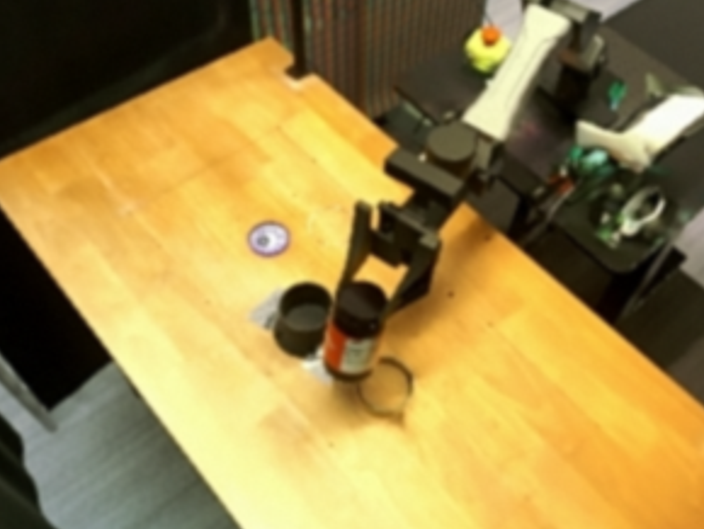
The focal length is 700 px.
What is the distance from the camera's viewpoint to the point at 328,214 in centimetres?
117.3

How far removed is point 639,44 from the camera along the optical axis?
58.33 inches

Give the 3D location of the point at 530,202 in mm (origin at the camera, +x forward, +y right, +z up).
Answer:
(1186, 314, 110)

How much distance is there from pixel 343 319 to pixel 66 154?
2.223ft

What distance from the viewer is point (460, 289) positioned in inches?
43.06

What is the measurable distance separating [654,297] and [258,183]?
56.99 inches

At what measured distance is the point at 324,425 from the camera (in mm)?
966

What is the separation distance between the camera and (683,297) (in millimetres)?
2112

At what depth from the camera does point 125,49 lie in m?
1.35

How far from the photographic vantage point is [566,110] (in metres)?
1.27

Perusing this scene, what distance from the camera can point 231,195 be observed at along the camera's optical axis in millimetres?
1192

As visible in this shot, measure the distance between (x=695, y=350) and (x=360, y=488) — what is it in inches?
58.59

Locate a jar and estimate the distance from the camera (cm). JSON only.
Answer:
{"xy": [365, 302], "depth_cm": 83.4}

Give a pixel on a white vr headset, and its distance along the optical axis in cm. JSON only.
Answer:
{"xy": [632, 137], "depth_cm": 103.4}

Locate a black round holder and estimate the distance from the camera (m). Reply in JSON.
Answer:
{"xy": [299, 338], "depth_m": 0.997}

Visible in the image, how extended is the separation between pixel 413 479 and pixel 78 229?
25.71 inches

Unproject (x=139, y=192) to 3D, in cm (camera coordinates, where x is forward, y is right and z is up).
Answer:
(119.0, -34.7, 12.2)
